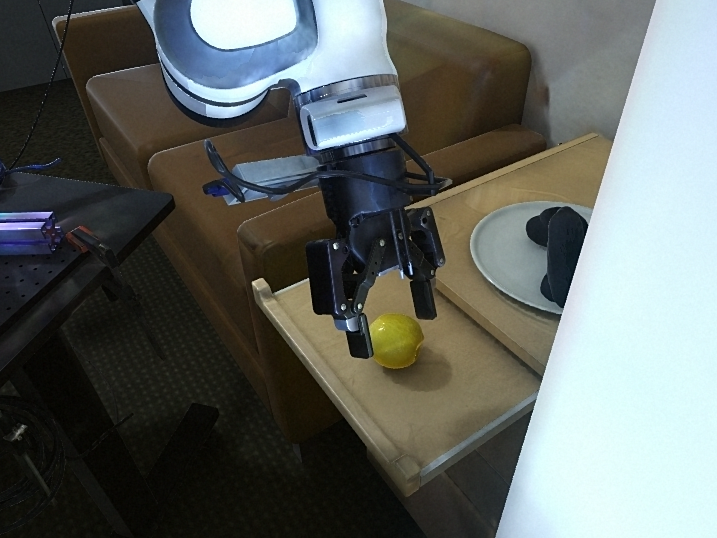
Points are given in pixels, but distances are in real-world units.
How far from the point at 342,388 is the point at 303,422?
1.950 feet

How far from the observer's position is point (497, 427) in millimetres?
612

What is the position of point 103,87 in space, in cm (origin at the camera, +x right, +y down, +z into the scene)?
(-92.3, -65.7, 194.5)

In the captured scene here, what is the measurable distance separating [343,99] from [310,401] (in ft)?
2.94

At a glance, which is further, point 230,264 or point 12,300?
point 230,264

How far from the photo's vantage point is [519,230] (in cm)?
82.0

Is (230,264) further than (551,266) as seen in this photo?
Yes

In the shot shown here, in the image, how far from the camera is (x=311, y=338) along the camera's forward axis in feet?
2.36

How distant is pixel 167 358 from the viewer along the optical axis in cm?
162.2

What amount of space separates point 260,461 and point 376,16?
1193 mm

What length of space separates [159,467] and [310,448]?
350 mm

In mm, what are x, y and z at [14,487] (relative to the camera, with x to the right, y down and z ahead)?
(-443, 282, 691)

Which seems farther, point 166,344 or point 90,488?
point 166,344

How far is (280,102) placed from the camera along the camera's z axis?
1.76 m

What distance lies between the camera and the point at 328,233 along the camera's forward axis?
3.057 feet

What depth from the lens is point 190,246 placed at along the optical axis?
1.44 m

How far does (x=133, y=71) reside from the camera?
206.1 cm
